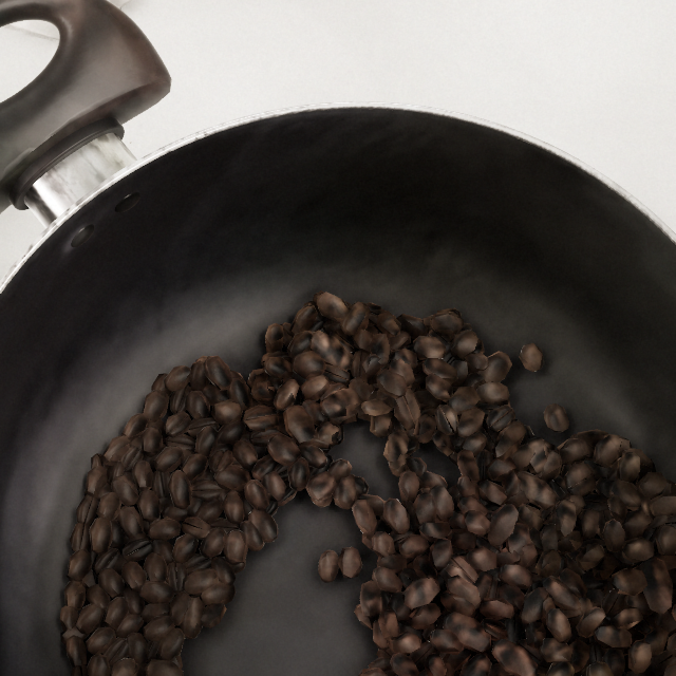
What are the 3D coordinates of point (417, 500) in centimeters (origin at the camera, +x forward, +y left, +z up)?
(78.6, -2.5, -5.1)

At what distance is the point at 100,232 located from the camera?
742 millimetres

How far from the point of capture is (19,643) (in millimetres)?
774

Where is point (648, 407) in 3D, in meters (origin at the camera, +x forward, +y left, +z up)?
(0.794, -0.099, -0.022)

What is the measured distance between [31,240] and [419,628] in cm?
18.5

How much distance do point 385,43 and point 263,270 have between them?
0.10 m

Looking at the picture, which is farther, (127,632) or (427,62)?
(427,62)

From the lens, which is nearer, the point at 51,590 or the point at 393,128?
the point at 393,128

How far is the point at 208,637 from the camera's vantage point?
0.78m

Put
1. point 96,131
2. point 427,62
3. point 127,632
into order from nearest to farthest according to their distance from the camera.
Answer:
1. point 96,131
2. point 127,632
3. point 427,62

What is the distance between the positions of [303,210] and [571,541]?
5.32 inches

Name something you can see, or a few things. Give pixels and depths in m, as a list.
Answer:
- dark beans (327, 479): 0.791 m

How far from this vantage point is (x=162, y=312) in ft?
2.64

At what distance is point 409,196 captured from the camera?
78.6 centimetres

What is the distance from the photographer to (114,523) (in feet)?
2.59

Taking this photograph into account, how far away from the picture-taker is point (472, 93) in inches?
33.16

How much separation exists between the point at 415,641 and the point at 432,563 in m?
0.03

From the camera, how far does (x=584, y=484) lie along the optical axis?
791 mm
